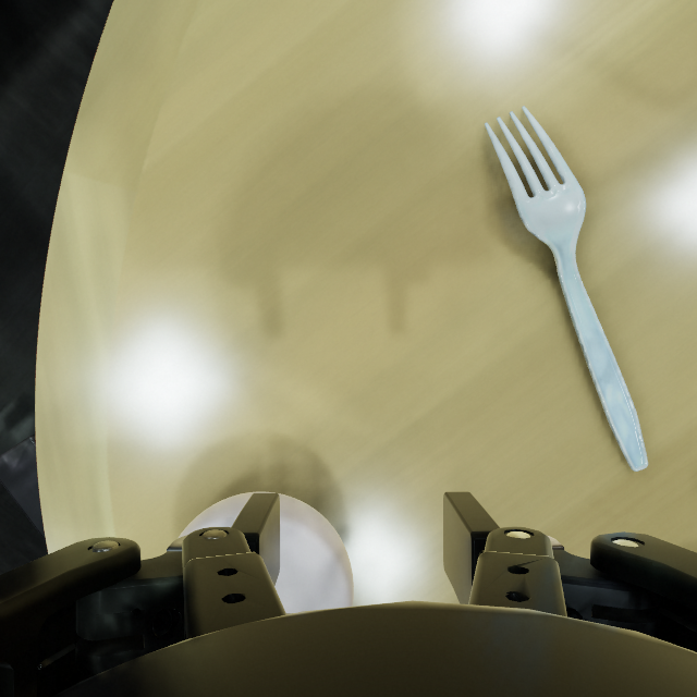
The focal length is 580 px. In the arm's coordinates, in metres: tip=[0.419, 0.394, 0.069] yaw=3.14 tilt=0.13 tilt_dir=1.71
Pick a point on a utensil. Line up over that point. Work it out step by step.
Utensil: at (557, 205)
Spot straight below the gripper: (352, 438)
Gap right in the picture ≈ 0.078 m
Gap up in the picture ≈ 0.096 m
Picture right, in the arm's axes = (cos(yaw), sin(yaw)) = (cos(3.14), sin(3.14)) = (-1.000, 0.002)
Picture up, in the arm's axes = (-sin(yaw), cos(yaw)) = (-0.002, -1.000)
Move = gap right × picture right + gap up × picture up = 0.078 × (-1.000, 0.002) + 0.096 × (-0.002, -1.000) = (-0.078, -0.096) m
Goal = tip + move = (0.419, 0.394) + (-0.078, -0.096) = (0.341, 0.298) m
Distance to move = √((-0.078)² + (-0.096)²) = 0.124 m
Already lined up (within 0.02 m)? 0.124 ≥ 0.02, so no
